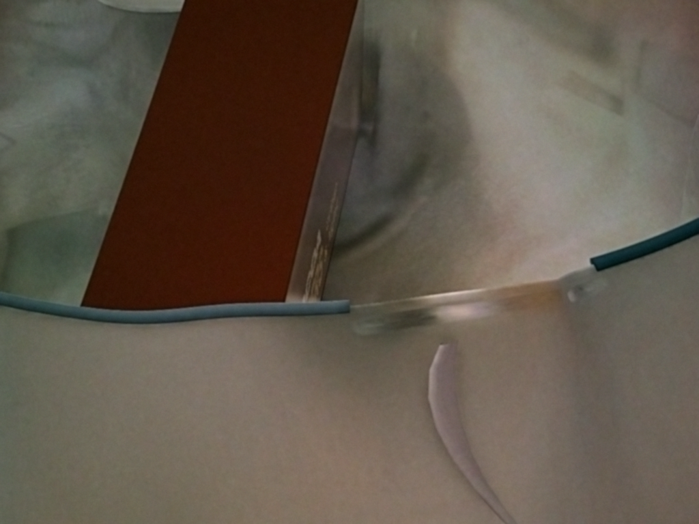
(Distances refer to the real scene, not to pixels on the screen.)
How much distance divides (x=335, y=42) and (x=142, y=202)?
0.086 m

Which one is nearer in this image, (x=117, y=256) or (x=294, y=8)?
(x=117, y=256)

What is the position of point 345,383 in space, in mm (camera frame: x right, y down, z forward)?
(-1, 25, 523)

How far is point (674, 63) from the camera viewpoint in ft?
2.290

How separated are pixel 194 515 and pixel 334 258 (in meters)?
0.188

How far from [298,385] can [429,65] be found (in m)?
0.228

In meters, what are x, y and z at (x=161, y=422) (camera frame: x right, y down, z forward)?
(-0.038, 0.033, 0.524)

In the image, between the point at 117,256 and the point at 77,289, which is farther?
the point at 77,289

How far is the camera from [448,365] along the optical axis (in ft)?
1.719

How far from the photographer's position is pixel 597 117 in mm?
710

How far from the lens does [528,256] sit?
0.695 metres

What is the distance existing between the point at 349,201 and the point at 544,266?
64mm

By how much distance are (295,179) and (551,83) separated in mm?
109

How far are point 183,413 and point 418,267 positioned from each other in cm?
18.4

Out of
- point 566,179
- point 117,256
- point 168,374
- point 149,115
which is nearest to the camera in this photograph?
point 168,374

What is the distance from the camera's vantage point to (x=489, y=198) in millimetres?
711

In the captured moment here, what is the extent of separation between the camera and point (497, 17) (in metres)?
0.729

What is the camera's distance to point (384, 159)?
0.730 metres

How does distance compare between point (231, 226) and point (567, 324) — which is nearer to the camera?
point (567, 324)

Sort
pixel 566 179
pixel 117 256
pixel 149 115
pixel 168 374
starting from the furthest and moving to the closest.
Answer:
pixel 566 179, pixel 149 115, pixel 117 256, pixel 168 374

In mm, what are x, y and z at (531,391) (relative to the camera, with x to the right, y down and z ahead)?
(37, 26, 527)

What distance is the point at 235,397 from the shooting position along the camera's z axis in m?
0.521

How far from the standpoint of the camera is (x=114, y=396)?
0.524m
